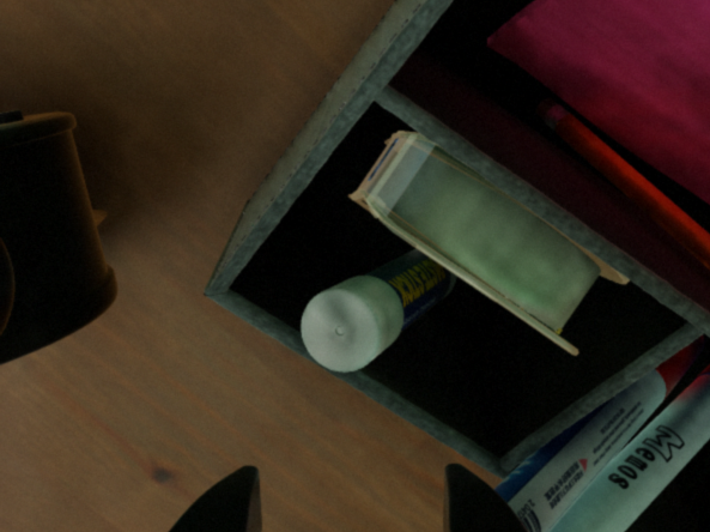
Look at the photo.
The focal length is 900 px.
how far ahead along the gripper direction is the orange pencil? 4.5 inches
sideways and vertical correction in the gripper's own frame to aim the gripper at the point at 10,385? left by 4.9 inches, down by 2.2 inches
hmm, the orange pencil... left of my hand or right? right
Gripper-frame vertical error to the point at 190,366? down by 1.9 inches
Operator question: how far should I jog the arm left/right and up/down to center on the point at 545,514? right by 1.7 inches, down by 1.3 inches
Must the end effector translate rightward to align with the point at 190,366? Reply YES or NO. NO
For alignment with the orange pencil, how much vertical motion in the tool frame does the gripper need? up by 1.3 inches
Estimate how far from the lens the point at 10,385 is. 12.3 inches
